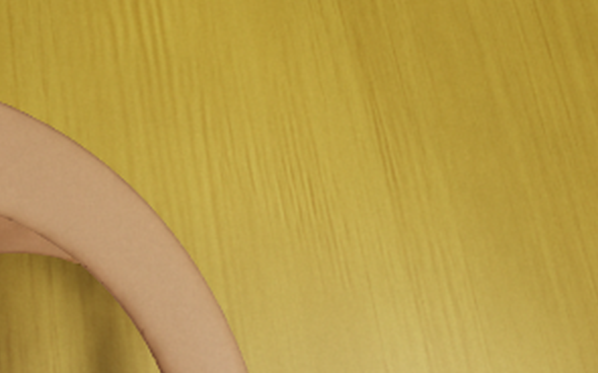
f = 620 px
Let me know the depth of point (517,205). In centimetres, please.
Approx. 35.4 centimetres
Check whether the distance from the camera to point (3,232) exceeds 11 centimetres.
Yes
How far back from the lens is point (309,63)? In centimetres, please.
Approx. 32.7 centimetres
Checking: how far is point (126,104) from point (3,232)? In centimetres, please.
Approx. 9.9 centimetres
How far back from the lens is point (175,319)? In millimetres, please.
Approx. 102 millimetres
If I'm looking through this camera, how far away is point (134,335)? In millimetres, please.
Approx. 259 millimetres
